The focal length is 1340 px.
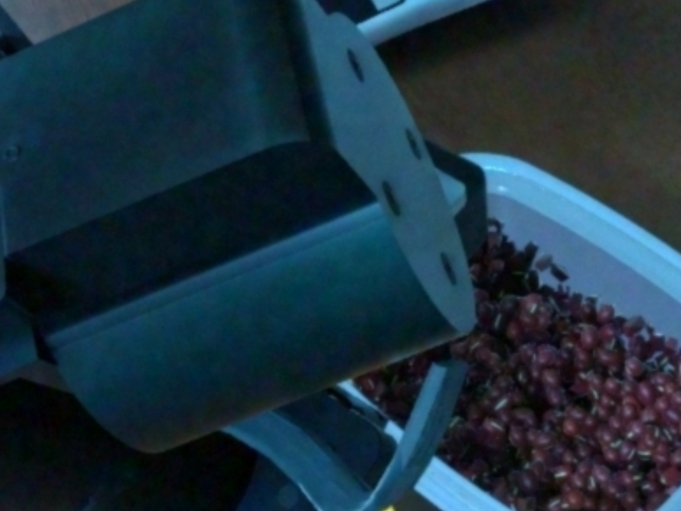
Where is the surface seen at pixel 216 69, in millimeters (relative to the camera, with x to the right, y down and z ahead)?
(-17, -26, 192)

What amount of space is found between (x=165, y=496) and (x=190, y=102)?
11.3cm

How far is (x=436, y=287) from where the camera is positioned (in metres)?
0.21

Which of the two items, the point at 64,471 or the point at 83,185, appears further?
the point at 64,471

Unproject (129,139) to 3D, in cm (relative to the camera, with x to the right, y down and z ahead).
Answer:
(-3.0, -1.6, 19.2)

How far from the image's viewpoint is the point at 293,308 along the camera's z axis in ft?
0.66

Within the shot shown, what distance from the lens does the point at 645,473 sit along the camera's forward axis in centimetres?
47.3

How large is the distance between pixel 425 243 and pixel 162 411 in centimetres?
5.0

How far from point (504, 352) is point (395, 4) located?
193 millimetres

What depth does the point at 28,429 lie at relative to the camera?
231 millimetres

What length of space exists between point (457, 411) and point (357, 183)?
0.31 meters

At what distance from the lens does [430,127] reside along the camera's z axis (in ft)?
1.97

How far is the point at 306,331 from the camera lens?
0.20 meters

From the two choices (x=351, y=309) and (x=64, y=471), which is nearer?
(x=351, y=309)

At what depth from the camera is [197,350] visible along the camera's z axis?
0.21 metres

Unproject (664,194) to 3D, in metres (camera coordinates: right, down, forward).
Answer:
(0.135, -0.026, 0.560)

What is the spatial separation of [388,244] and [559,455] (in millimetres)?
292

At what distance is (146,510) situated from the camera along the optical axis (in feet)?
0.90

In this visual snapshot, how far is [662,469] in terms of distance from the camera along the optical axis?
45.9cm

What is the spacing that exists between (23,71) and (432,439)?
0.09 metres
